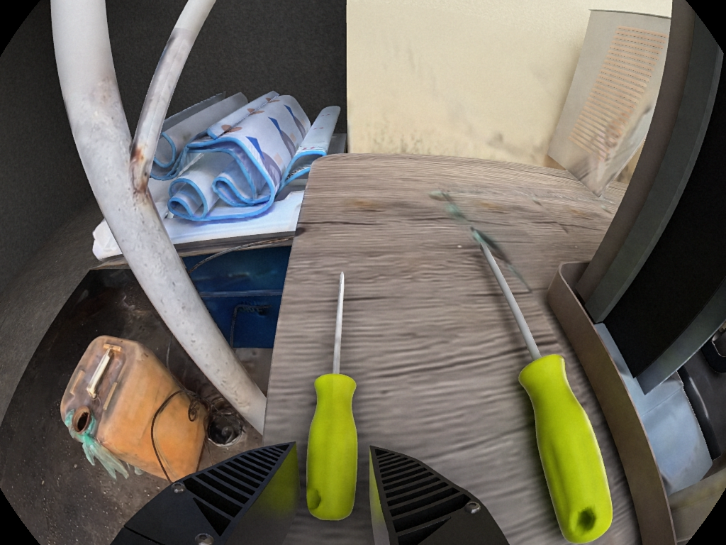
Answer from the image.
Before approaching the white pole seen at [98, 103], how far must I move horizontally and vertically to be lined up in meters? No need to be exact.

0.27m to the left and 0.27m up in the tool frame.

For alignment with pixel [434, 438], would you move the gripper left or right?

Easy: right.

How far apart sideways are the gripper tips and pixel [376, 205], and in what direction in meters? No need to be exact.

0.02m to the right or so.

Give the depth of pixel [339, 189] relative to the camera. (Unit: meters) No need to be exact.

Approximately 0.27m.

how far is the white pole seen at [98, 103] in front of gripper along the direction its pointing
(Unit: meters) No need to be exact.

The white pole seen at [98, 103] is 0.06m ahead.

